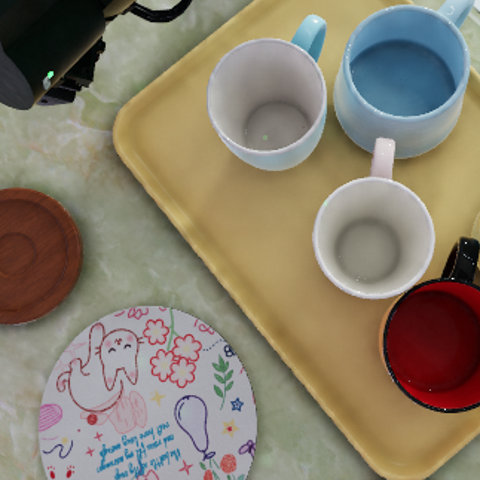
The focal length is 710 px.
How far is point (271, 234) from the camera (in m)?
0.573
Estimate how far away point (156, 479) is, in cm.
54.8
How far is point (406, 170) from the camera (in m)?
0.577
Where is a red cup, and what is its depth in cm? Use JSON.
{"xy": [430, 323], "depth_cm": 55.1}
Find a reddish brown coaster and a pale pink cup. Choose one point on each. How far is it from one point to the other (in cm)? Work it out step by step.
Reddish brown coaster: pixel (2, 248), depth ≈ 57.3 cm
Pale pink cup: pixel (366, 217), depth ≈ 56.2 cm
Difference in the image plane ≈ 29.4 cm
Depth difference = 57.3 - 56.2 = 1.1 cm
Distance = √(difference in the image plane² + depth difference²) = √(29.4² + 1.1²) = 29.4 cm
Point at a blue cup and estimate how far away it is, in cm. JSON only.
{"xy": [397, 86], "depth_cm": 58.0}
